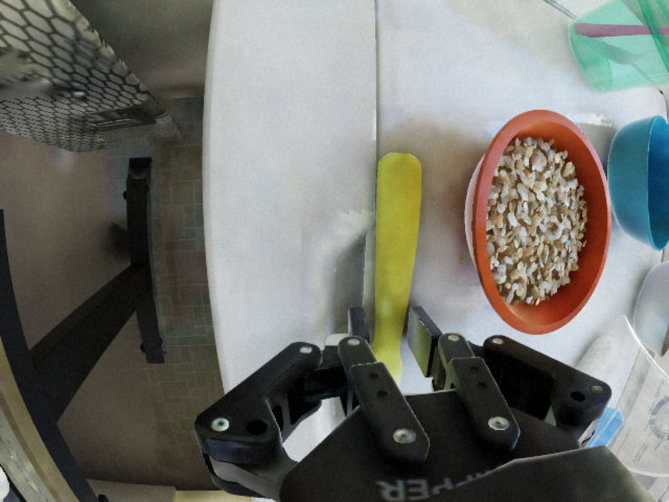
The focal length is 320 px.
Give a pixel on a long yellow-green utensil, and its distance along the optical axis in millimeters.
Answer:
[389,282], 156 millimeters

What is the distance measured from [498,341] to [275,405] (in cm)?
9.0

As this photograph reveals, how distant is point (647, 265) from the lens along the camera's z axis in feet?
0.80

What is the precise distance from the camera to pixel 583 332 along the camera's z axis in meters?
0.21

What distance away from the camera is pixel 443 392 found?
0.09 m

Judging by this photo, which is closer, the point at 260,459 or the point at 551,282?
the point at 260,459

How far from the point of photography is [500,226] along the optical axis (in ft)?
0.45

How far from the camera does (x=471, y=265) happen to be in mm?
169

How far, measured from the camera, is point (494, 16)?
0.14 metres

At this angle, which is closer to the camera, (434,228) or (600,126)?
(434,228)

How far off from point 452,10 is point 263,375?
0.20 m

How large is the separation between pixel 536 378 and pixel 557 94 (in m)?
0.18

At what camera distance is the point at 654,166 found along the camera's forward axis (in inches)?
7.48

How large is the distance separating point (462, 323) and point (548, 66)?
0.598 feet

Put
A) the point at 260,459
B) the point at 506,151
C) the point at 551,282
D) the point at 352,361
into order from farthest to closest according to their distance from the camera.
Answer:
the point at 551,282, the point at 506,151, the point at 352,361, the point at 260,459

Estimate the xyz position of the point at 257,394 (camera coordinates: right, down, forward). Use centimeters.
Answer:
(-2.3, 4.2, 8.6)

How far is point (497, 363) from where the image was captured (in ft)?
0.37

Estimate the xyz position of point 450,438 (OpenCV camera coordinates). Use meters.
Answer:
(0.030, 0.049, 0.071)
